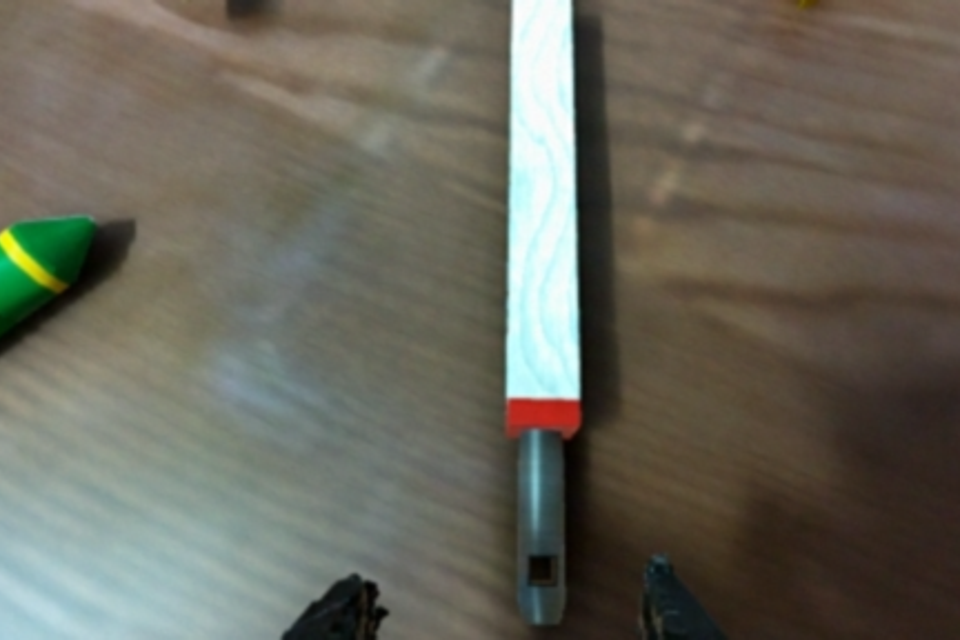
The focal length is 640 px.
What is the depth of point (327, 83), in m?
0.19
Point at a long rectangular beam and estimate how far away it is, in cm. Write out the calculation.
Position in the image: (534, 418)
Edge pixels: (508, 312), (577, 312)
Size in the image = 577 - 508 = 69 px
Physical size ≈ 1.6 cm
Depth = focal length · physical size / size in the image = 640 · 1.6 / 69 = 14.8 cm
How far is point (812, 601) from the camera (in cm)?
14.6
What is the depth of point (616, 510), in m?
0.15
